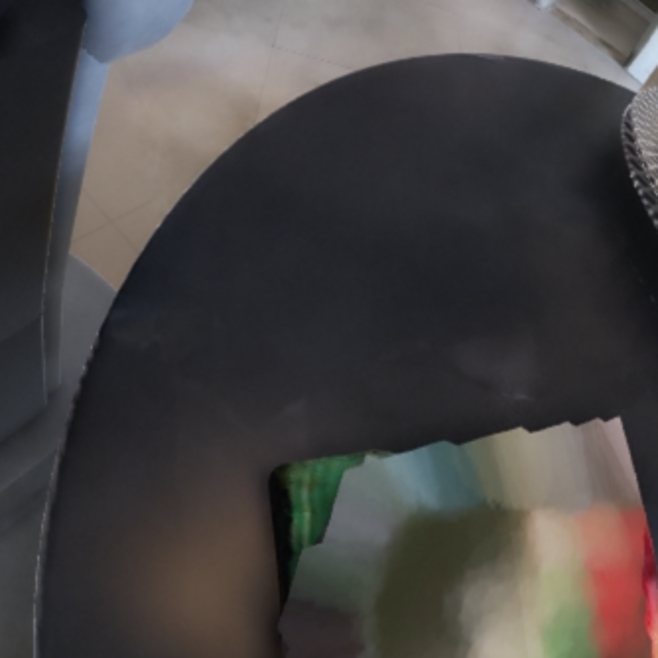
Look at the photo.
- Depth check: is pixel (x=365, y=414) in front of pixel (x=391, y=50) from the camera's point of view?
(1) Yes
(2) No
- 1
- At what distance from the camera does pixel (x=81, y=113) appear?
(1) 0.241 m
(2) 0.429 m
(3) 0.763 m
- 1
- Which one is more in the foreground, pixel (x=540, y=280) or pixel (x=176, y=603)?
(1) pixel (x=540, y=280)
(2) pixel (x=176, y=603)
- 2
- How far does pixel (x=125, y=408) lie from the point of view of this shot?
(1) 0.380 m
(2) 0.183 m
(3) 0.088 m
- 2
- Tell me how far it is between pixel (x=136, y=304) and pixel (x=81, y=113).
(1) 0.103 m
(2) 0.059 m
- 1
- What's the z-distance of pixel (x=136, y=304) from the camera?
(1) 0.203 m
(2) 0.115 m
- 1
